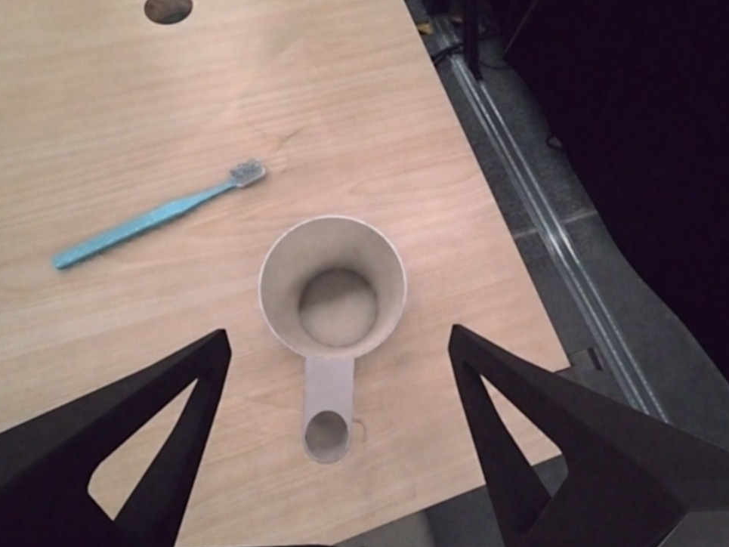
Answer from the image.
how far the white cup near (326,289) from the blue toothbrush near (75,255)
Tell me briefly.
~20.4cm
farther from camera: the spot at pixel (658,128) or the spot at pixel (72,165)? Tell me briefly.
The farther one is the spot at pixel (658,128).
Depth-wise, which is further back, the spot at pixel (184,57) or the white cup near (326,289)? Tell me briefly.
The spot at pixel (184,57) is deeper.
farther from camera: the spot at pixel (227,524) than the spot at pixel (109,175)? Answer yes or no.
no
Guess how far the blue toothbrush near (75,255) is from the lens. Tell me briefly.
The blue toothbrush near (75,255) sits about 22.5cm away.
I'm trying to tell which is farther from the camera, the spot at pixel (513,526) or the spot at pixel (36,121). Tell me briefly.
The spot at pixel (36,121) lies farther out.
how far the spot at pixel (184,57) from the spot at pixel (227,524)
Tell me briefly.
It comes to 41.1cm.
